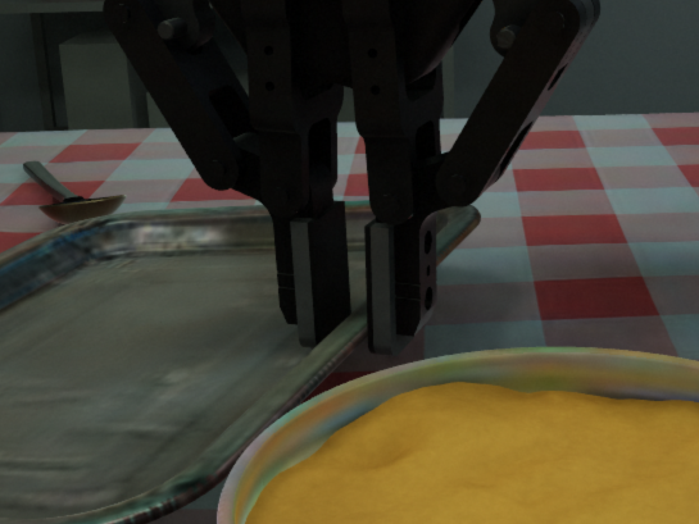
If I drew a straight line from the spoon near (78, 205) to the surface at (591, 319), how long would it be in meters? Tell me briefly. Straight line: 0.227 m.
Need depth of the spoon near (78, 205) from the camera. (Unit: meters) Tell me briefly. It's about 0.532 m away.
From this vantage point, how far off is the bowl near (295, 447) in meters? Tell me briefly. 0.239 m from the camera.
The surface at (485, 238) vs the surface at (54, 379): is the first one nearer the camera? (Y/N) N
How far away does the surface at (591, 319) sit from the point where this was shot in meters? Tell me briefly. It's 0.423 m away.
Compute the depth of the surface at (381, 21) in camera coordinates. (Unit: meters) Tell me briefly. The surface at (381, 21) sits about 0.300 m away.
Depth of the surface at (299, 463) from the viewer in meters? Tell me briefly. About 0.240 m.
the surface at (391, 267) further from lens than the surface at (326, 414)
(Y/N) Y
